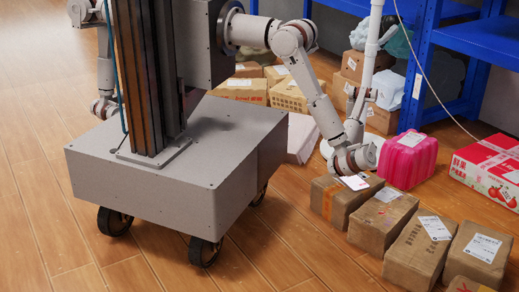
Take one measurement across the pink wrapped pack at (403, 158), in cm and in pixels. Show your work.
Real size: about 25.7 cm
Edge pixels: (379, 153), (435, 165)
Apparent size = sqrt((435 - 379)^2 + (165 - 153)^2) = 57 px
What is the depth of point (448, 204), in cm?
200.6
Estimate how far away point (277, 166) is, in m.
1.851
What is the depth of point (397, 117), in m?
2.474
